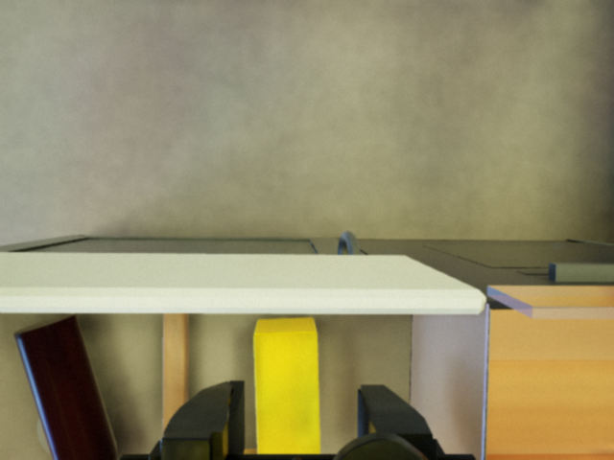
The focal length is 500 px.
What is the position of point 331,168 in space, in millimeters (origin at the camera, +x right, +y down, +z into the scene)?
(34, -86, 690)

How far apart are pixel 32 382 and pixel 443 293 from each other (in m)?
0.182

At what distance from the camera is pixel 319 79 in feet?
2.240

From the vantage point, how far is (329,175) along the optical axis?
691 millimetres

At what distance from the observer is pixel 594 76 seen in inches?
27.43

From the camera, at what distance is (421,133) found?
0.692 metres

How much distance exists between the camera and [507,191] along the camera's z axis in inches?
27.61

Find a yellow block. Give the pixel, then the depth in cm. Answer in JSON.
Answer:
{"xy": [295, 380], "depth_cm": 22.0}

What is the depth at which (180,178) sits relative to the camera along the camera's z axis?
0.683 metres

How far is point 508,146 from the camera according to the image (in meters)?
0.698

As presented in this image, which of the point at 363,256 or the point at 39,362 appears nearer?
the point at 39,362

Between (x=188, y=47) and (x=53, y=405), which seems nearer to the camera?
(x=53, y=405)

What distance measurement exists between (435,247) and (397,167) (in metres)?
0.185

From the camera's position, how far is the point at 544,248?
1.797 feet

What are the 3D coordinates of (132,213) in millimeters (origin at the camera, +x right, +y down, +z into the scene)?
(-239, -23, 683)

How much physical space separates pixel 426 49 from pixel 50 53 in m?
0.508

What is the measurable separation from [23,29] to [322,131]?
0.421 m

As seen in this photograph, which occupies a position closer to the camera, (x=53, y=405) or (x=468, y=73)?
(x=53, y=405)
